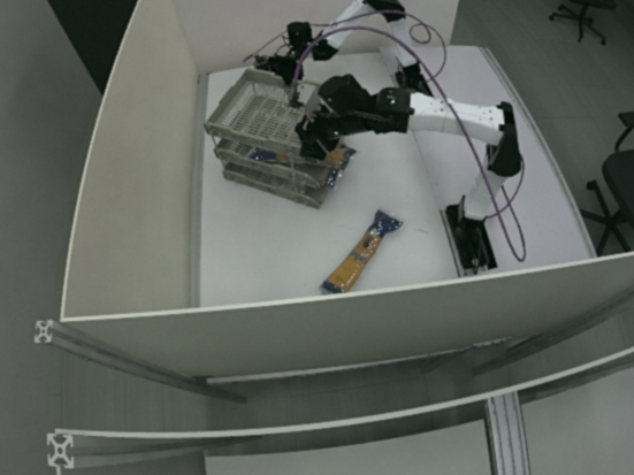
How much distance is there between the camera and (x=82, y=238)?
51.7cm

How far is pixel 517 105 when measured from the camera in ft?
4.322

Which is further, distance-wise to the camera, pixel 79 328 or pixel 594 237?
pixel 594 237

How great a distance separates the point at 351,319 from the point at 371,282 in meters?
0.495

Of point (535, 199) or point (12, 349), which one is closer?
point (535, 199)

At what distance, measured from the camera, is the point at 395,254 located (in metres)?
1.053

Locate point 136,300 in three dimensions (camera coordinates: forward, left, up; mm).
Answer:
(682, 345, -119)

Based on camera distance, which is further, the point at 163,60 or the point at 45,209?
the point at 45,209

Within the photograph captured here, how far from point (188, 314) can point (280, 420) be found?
1300mm

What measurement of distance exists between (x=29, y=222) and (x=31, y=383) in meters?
0.855

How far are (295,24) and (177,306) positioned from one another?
86.4 cm

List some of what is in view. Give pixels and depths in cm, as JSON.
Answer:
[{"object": "pasta bag", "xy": [341, 273], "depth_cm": 100.2}]

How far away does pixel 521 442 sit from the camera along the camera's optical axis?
80.4 centimetres

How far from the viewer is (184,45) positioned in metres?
1.259

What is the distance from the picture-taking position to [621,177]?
150.3 cm

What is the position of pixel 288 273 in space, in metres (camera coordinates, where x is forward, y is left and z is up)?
(1.038, 0.077, -0.096)

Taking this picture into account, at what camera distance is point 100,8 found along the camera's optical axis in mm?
1187

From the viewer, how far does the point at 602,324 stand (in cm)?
165.7
